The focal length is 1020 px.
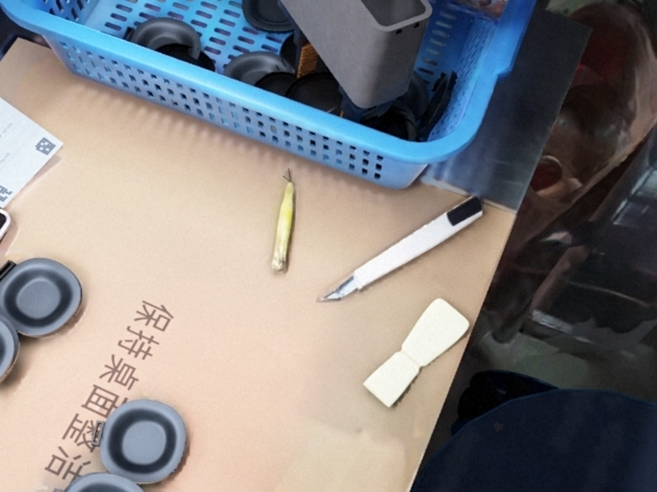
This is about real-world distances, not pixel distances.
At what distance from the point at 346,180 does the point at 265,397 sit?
203 millimetres

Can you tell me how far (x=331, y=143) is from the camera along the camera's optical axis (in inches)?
31.70

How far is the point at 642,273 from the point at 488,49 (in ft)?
2.122

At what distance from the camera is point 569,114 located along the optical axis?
52.84 inches

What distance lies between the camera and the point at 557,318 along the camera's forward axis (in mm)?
1457

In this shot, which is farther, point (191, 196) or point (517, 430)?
point (517, 430)

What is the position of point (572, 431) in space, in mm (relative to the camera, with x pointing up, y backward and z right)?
(-231, -1265, 304)

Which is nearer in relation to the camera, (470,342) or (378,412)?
(378,412)

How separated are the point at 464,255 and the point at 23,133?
1.258 feet

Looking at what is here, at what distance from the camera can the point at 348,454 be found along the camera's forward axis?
0.761 metres

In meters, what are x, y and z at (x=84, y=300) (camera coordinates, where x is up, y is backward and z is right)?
(-0.043, -0.798, -0.192)

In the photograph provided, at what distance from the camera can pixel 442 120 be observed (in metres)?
0.850

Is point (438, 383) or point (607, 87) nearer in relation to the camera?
point (438, 383)

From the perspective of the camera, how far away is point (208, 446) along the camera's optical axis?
0.756 meters

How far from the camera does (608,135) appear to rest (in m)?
1.286

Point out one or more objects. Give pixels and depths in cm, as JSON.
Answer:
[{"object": "cream scraper", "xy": [391, 380], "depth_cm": 78.1}, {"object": "white utility knife", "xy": [359, 281], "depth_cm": 81.6}, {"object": "blue plastic basket", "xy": [492, 57], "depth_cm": 78.4}]

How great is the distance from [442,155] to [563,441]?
63.5 cm

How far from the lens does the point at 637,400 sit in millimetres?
1290
